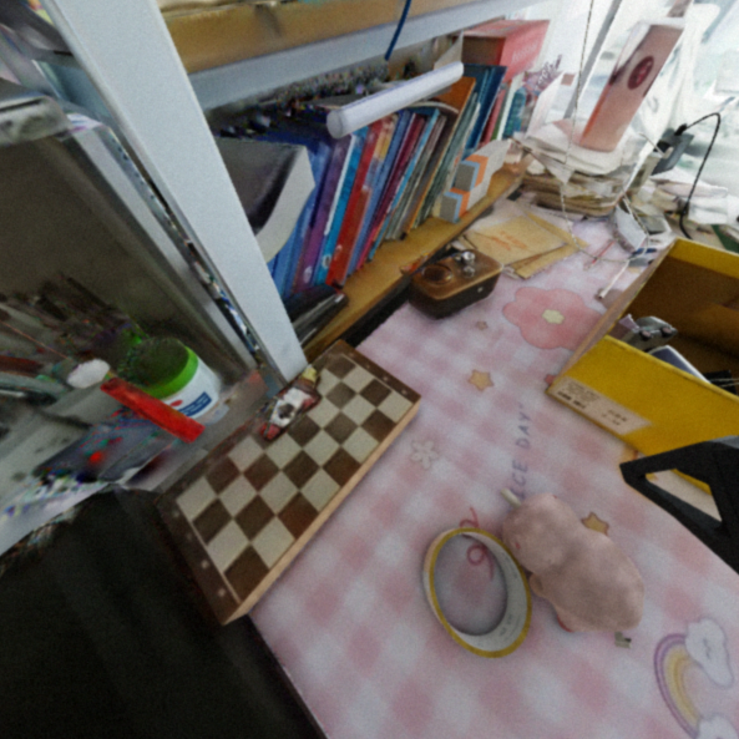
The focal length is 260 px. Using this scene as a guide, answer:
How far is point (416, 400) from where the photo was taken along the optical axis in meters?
0.316

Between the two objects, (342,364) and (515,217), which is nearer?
(342,364)

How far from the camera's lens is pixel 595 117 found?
1.836 feet

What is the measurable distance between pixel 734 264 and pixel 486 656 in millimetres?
509

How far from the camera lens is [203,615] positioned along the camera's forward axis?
220 millimetres

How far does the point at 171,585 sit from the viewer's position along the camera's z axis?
0.223 metres

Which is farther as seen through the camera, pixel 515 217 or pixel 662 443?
pixel 515 217

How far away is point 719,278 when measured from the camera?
35.5 cm

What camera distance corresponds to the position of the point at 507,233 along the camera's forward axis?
1.831 feet

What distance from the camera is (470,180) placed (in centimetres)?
51.5

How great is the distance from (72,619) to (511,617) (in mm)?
363

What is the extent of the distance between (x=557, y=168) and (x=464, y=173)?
7.76 inches

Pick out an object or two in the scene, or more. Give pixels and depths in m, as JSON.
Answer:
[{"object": "wooden chess box", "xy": [237, 561], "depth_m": 0.229}, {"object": "pink box", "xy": [639, 52], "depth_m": 0.480}, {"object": "tan booklet", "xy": [507, 233], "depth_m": 0.558}, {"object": "pink plush toy", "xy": [587, 592], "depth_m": 0.200}, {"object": "yellow tape roll", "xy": [514, 623], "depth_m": 0.222}]

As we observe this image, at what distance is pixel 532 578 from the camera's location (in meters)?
0.237

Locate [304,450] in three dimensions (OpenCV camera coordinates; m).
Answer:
(-0.077, 0.092, 0.285)

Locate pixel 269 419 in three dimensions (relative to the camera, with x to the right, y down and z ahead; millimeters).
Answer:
(-124, 62, 307)

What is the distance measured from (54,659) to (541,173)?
97.5 cm

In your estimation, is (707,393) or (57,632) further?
(707,393)
